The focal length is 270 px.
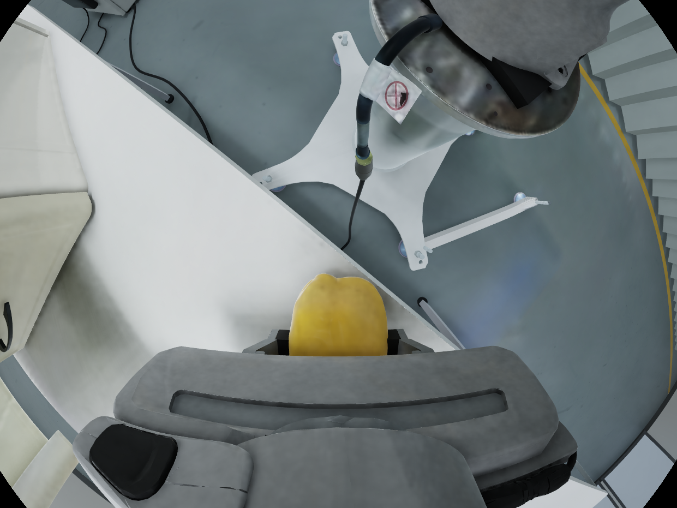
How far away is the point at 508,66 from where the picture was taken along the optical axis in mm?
157

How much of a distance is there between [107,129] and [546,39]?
387mm

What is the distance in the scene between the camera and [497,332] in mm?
1057

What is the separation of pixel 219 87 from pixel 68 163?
880mm

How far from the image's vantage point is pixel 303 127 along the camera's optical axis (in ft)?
2.902

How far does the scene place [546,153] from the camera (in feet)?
2.949

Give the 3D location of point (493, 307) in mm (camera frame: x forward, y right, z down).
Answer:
(1031, 667, 228)

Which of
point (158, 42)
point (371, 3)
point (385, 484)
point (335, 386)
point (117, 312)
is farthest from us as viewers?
point (158, 42)

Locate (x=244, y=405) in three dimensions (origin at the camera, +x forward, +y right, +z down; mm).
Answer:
(96, -38, 62)

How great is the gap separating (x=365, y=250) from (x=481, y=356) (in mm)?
854

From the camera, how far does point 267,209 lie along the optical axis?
0.205 metres

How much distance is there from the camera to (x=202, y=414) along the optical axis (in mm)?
87

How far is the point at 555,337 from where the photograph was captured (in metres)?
1.080

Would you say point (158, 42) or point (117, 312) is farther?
point (158, 42)

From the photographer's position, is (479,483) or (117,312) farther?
(117,312)

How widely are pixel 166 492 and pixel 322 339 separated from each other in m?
0.121

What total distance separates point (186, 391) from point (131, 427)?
42 millimetres

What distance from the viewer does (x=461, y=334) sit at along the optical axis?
1.052 metres

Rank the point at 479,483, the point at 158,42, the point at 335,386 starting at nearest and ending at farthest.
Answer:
1. the point at 479,483
2. the point at 335,386
3. the point at 158,42

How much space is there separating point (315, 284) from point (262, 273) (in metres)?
0.070

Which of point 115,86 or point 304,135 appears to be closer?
point 115,86

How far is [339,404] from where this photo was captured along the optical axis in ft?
0.320

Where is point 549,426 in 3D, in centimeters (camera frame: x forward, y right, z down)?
(6.8, 8.2, 6.6)
